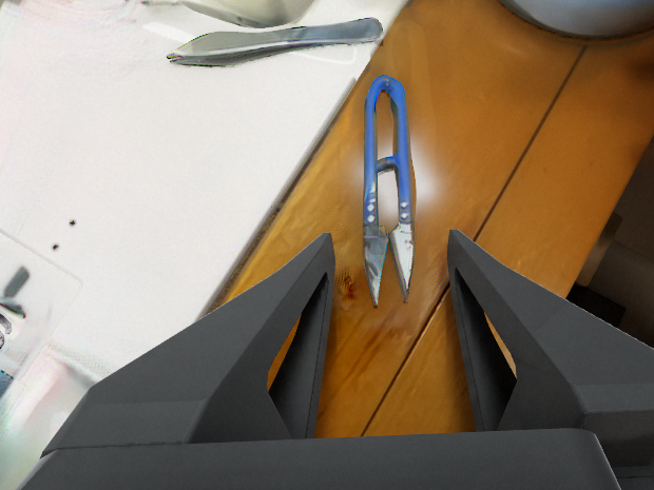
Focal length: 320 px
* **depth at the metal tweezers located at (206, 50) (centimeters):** 16.3
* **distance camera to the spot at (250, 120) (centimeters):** 16.5
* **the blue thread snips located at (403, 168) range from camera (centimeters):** 14.6
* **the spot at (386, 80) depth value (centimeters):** 14.7
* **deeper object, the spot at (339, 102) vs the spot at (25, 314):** spot at (25, 314)
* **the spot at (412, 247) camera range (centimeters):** 14.9
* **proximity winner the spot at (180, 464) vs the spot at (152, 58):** spot at (180, 464)
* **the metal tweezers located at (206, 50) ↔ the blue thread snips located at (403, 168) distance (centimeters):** 11.0
